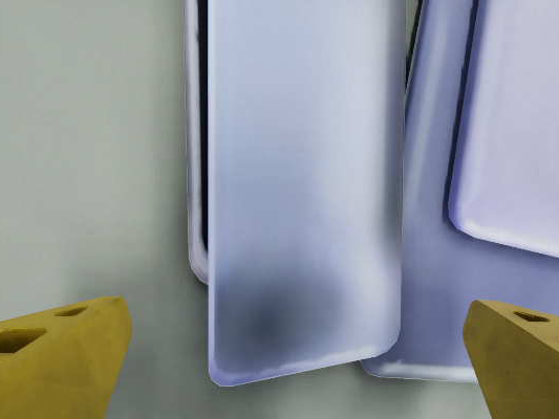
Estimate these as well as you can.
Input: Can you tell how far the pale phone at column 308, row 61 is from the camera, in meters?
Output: About 0.112 meters
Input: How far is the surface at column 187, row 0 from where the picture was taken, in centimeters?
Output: About 11.9 centimeters
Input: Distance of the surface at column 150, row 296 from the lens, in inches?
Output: About 5.9 inches
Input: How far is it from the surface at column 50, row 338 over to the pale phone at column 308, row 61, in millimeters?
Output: About 102 millimeters
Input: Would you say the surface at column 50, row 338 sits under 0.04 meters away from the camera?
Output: No
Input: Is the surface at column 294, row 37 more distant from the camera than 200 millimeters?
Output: No
